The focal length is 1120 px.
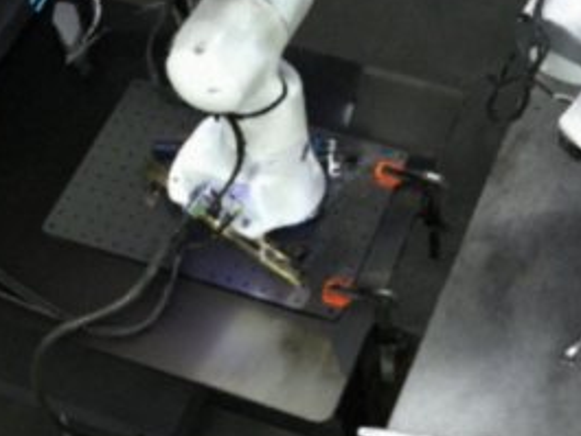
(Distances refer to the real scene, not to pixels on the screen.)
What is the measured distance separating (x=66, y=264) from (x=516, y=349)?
652 mm

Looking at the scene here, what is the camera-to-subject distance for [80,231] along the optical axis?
1650 millimetres

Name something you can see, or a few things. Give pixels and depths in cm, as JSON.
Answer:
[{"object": "silver fork", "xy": [564, 358], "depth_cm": 140.3}]

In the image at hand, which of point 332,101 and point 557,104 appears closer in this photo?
point 557,104

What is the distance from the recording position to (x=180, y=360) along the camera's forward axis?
1531 millimetres

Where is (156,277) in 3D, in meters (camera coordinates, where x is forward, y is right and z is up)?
(1.609, -0.188, -0.084)

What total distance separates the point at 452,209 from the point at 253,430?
73.0 cm

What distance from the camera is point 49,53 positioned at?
186.8cm

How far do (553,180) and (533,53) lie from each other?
1.369 ft

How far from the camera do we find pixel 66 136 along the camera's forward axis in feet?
5.80

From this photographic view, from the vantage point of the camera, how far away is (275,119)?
1.42 metres

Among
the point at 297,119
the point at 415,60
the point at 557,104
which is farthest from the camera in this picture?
the point at 415,60

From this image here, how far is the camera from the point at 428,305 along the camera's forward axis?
2.56 m

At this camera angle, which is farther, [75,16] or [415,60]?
[415,60]

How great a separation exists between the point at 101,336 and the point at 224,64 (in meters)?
0.49

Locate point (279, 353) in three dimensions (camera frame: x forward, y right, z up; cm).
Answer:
(152.2, -1.4, -18.4)

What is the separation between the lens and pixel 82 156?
5.718 feet

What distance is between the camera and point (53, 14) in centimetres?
184.3
